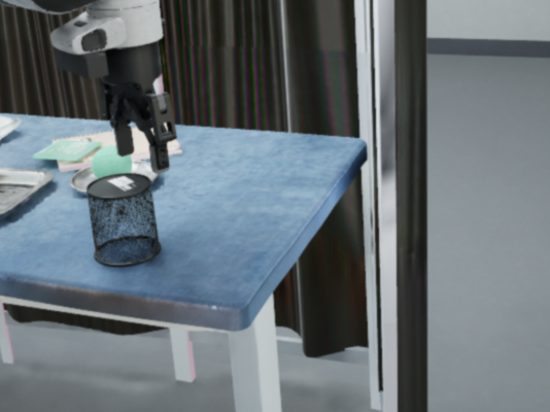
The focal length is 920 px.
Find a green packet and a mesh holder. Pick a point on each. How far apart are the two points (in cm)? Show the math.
Green packet: at (65, 146), depth ≈ 155.5 cm
Mesh holder: at (102, 189), depth ≈ 116.8 cm
Gap in the image plane ≈ 16.1 cm
Depth gap = 155.5 - 116.8 = 38.7 cm
Total distance = sqrt(gap in the image plane^2 + depth gap^2) = sqrt(16.1^2 + 38.7^2) = 41.9 cm
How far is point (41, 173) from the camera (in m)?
1.45
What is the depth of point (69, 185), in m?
1.44
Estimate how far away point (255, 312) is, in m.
1.10
